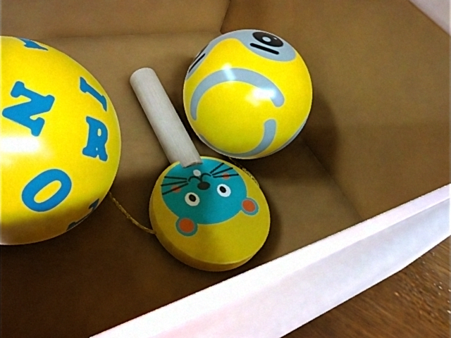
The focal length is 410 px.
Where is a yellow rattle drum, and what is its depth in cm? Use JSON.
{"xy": [215, 234], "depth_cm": 16.1}
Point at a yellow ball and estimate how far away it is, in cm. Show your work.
Position in the image: (242, 86)
Edges: (183, 94), (312, 94)
Apparent size = 312 - 183 = 129 px
Actual size ≈ 5.5 cm
Distance from the camera = focal length * actual size / apparent size = 410 * 5.5 / 129 = 17.5 cm
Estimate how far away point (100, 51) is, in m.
0.221
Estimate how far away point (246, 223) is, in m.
0.169
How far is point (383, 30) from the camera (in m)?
0.172
